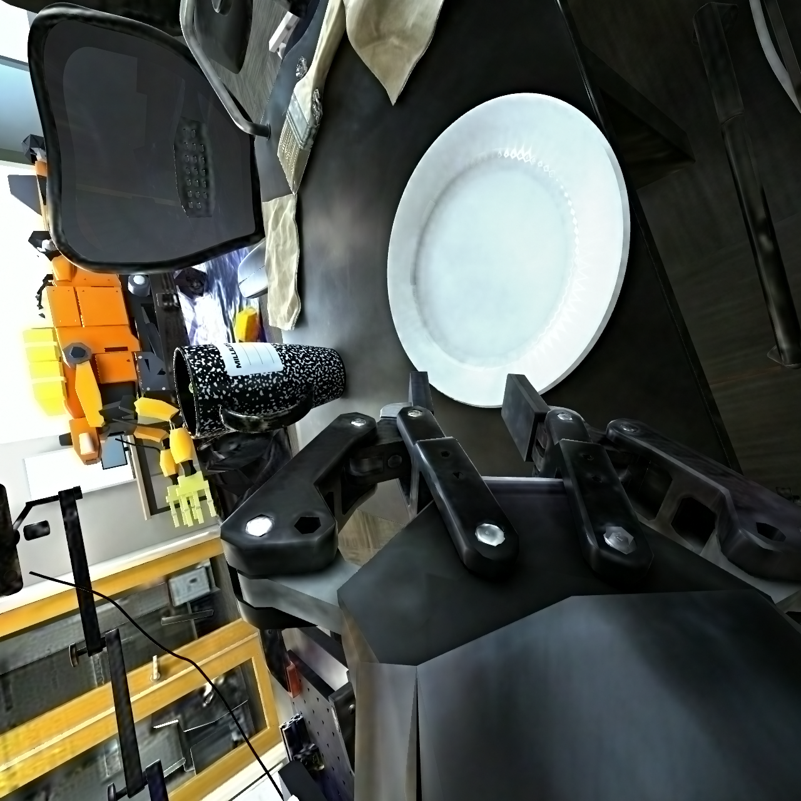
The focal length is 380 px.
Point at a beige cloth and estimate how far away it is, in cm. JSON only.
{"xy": [286, 250], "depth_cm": 48.9}
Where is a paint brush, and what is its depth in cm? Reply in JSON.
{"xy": [295, 135], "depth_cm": 40.4}
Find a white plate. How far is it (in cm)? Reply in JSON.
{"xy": [517, 246], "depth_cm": 23.8}
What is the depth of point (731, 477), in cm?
10.0
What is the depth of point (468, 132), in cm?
24.4
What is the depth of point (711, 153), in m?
0.685
